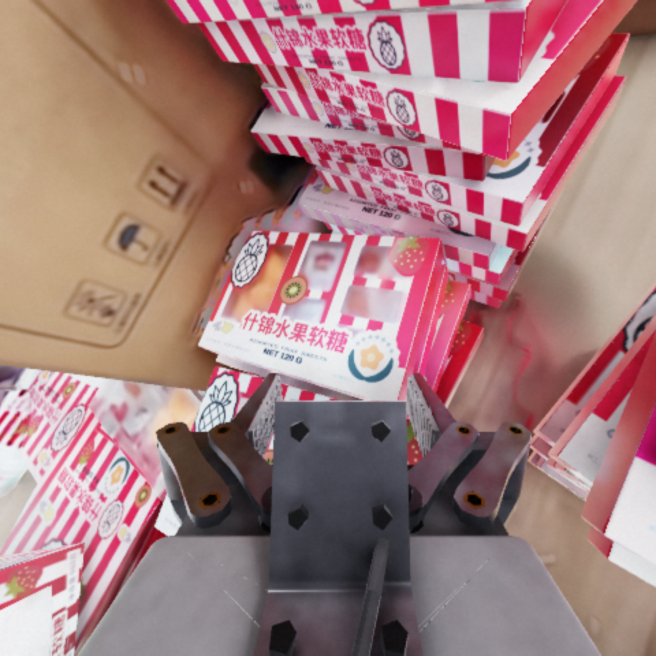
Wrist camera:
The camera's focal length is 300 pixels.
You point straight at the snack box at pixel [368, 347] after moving 1.7 cm right and 1.1 cm up.
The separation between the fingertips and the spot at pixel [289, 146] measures 21.4 cm.
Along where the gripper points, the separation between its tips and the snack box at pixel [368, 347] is 3.8 cm.
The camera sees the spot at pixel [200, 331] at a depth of 31.4 cm.
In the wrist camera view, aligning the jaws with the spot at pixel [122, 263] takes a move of 17.4 cm left and 6.9 cm up.
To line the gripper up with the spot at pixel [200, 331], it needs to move 15.2 cm left.
